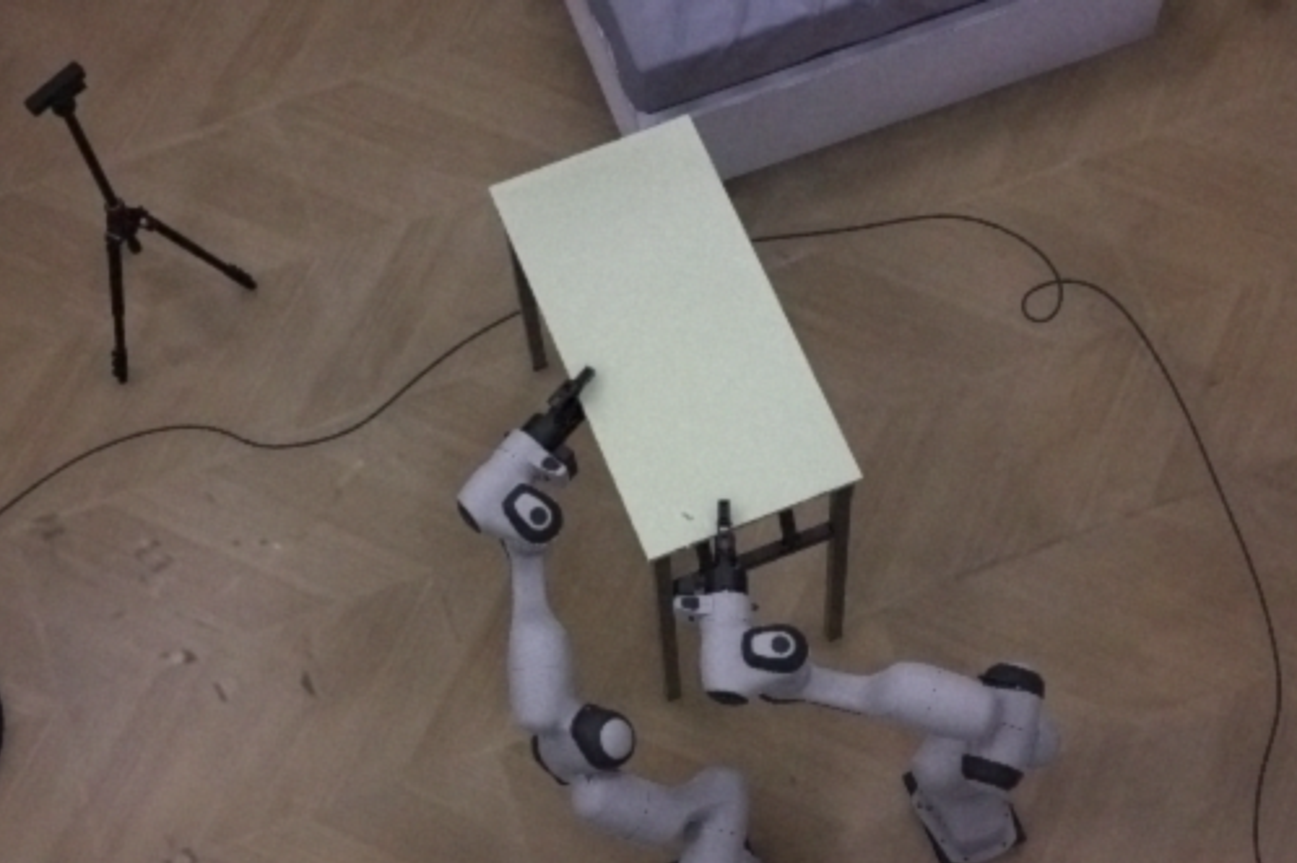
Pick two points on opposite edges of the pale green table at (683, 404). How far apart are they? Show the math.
True size: about 39.6 cm
Edge pixels: (595, 440), (803, 356)
Apparent size = sqrt((803 - 595)^2 + (440 - 356)^2) = 224 px
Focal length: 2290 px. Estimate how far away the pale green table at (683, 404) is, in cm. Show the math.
Depth = focal length * true size / apparent size = 2290 * 39.6 / 224 = 404.8 cm
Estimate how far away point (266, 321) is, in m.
4.968
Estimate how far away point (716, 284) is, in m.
4.094
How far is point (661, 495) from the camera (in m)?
3.935
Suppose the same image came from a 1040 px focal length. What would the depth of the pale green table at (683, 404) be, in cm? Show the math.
Depth = focal length * true size / apparent size = 1040 * 39.6 / 224 = 183.9 cm
